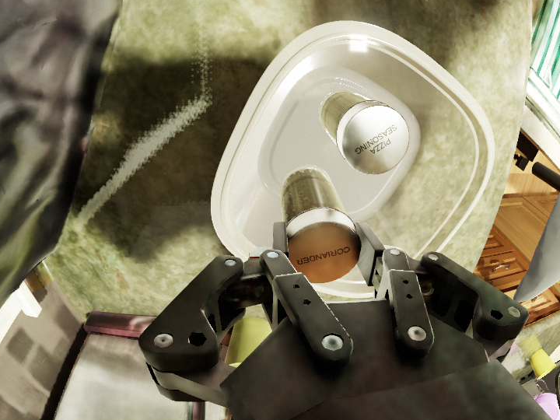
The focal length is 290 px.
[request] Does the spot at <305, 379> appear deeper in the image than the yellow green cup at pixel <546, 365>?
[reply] no
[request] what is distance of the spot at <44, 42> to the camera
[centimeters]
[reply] 14.3
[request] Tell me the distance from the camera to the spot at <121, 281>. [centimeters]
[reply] 32.6
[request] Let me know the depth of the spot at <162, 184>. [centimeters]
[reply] 26.3
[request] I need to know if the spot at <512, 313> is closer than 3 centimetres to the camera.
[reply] no
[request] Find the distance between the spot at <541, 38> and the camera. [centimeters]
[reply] 25.5
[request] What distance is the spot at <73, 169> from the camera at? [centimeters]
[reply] 23.9
